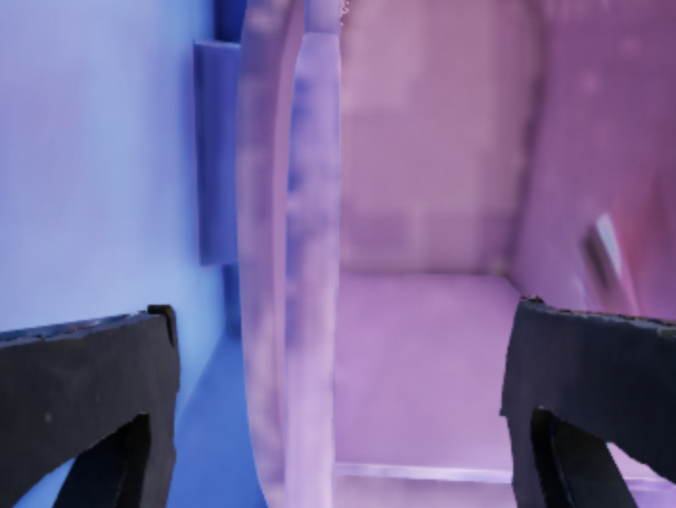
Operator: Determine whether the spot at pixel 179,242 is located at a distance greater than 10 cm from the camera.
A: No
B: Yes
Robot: B: Yes
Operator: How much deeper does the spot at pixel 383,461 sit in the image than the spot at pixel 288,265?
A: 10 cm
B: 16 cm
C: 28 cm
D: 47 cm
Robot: A: 10 cm
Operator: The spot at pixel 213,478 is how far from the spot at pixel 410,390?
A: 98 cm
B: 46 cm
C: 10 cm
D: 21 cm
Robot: C: 10 cm
